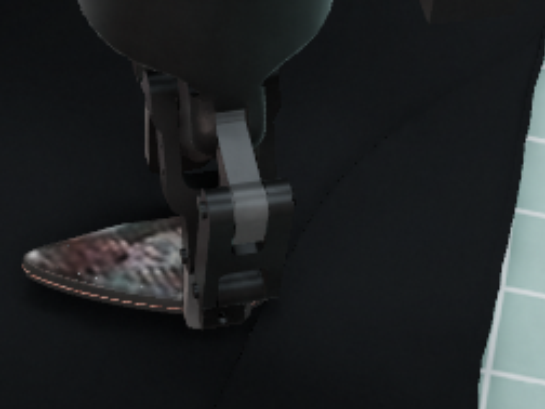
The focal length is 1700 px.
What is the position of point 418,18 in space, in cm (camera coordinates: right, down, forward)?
(6.0, -7.6, 69.7)

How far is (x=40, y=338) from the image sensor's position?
592 millimetres

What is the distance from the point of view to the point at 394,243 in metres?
0.62

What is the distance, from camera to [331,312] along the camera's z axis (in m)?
0.60

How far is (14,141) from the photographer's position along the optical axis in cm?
64.6

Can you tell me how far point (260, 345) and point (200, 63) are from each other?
153 millimetres

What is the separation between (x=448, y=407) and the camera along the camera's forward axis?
57.2 centimetres

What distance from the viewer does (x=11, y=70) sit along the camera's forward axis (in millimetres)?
669

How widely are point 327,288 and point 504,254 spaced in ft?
0.23

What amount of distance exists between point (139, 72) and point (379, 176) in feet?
0.41

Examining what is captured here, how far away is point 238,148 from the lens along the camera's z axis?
48.5 cm

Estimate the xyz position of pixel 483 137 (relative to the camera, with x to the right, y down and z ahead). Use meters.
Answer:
(0.082, -0.026, 0.658)

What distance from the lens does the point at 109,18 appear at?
1.543 ft

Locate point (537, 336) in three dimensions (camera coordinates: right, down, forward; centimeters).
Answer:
(9.6, 4.8, 61.0)

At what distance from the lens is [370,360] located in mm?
589

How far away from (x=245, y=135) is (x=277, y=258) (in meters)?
0.04

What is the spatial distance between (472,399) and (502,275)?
6.6 centimetres
